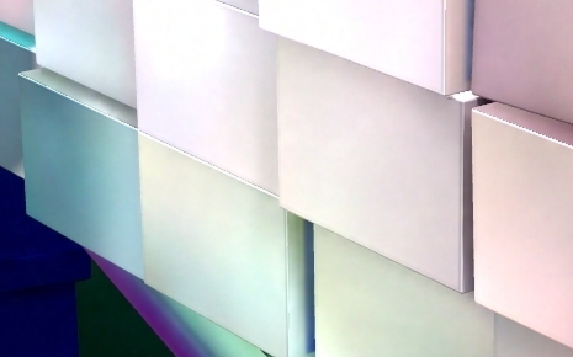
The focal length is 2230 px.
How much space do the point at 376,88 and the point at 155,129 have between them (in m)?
0.099

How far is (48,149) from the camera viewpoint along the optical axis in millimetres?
592

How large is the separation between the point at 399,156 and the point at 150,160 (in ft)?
0.358

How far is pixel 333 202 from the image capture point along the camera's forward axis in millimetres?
477

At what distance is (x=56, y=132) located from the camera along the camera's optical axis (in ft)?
1.926

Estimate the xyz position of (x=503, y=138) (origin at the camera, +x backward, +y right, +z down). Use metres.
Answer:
(-0.421, 0.041, -0.008)

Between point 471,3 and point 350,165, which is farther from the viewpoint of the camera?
point 350,165

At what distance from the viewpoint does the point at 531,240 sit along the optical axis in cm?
42.2

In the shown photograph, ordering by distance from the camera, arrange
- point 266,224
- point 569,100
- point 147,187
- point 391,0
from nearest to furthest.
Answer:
point 569,100
point 391,0
point 266,224
point 147,187

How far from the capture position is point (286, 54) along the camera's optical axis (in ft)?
1.574

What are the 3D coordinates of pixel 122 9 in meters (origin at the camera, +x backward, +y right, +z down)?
(-0.559, -0.041, -0.043)

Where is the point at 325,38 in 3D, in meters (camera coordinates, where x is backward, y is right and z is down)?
(-0.462, 0.008, -0.029)

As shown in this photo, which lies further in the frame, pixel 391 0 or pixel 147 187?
pixel 147 187

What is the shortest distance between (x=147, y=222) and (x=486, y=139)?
0.149 m

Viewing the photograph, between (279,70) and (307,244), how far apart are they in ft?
0.149

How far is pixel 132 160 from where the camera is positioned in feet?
1.825

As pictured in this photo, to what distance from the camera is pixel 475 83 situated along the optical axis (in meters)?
0.433

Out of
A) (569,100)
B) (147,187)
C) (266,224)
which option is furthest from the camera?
(147,187)

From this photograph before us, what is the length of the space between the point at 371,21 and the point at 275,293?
0.089 metres

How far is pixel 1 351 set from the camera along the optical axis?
1.779 m

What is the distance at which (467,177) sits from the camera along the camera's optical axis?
43.8cm

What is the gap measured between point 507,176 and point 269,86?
0.087 meters

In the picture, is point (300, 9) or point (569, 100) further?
point (300, 9)
